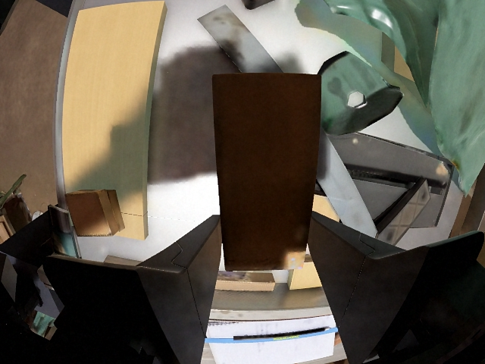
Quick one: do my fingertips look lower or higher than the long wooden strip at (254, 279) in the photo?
higher

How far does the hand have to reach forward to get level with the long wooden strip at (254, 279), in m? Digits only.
0.102

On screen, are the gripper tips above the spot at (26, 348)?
yes

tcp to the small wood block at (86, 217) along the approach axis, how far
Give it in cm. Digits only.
6.0

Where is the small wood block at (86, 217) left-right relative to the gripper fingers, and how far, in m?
left by 0.156

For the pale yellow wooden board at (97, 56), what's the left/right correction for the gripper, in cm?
left by 14.7

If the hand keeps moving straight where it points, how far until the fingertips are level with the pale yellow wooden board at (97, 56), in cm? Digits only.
9.8

